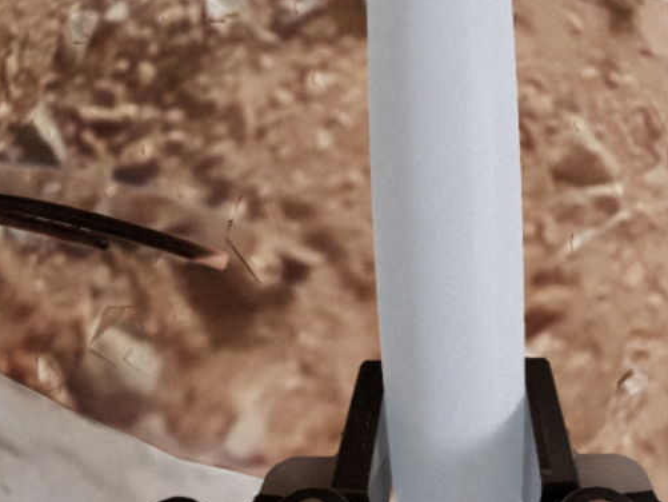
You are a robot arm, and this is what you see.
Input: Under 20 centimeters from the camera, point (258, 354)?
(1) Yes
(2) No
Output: (2) No
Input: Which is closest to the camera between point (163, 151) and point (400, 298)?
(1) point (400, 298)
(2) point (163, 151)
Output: (1) point (400, 298)
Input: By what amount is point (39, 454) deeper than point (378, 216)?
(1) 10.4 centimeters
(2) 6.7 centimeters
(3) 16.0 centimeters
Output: (3) 16.0 centimeters
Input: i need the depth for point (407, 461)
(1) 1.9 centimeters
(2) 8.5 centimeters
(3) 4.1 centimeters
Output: (2) 8.5 centimeters
